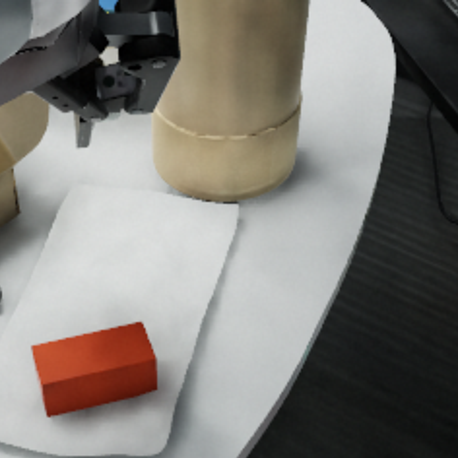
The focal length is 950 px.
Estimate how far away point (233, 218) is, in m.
0.581
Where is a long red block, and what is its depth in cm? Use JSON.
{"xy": [76, 367], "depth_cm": 47.4}
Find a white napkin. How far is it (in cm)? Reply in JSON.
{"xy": [156, 239], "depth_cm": 57.7}
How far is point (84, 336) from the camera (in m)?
0.488
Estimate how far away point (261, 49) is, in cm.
52.4
